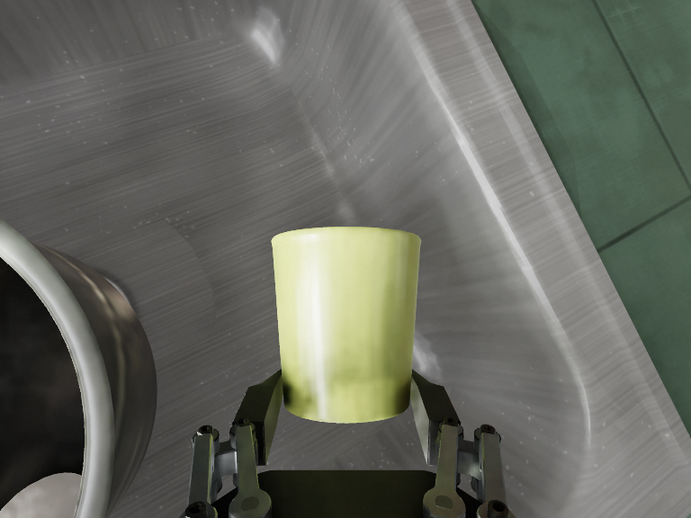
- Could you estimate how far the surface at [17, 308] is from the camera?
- 23.9 cm
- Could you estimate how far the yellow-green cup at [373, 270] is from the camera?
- 16.8 cm
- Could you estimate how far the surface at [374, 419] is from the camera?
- 16.7 cm
